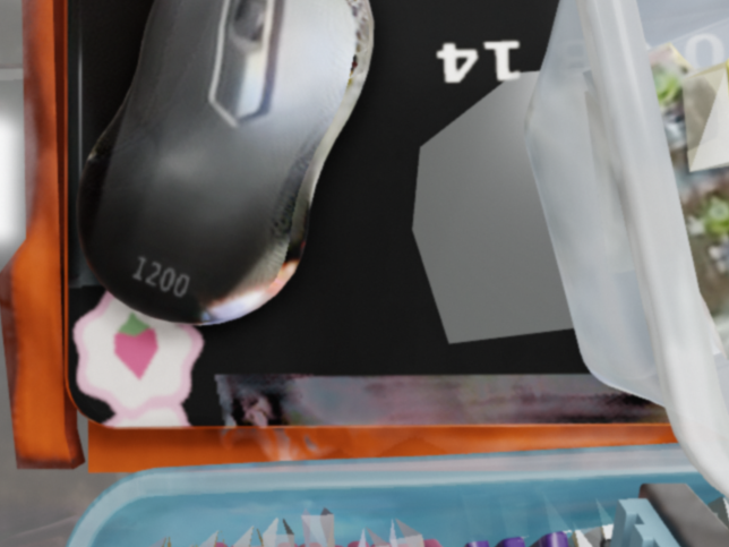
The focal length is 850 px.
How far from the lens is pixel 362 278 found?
0.27 metres

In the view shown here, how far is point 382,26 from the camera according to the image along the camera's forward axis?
0.909ft

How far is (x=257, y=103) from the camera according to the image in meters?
0.25

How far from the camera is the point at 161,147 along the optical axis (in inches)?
9.51

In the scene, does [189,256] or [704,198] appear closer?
[189,256]

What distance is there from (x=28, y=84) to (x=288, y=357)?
131 millimetres

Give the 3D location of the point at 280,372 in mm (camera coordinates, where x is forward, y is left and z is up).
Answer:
(267, 27, -31)

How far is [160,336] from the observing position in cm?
26.5

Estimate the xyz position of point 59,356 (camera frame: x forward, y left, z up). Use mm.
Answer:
(283, 105, -28)

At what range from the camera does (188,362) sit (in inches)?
10.45

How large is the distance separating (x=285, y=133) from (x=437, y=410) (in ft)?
0.32

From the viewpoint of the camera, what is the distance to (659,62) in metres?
0.26

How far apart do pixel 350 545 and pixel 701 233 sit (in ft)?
0.46

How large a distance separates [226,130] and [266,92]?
16 mm

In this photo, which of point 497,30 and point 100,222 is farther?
point 497,30

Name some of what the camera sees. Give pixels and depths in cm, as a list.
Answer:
- computer mouse (232, 202): 24.4 cm

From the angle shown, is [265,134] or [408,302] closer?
[265,134]

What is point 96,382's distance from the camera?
26.3 cm
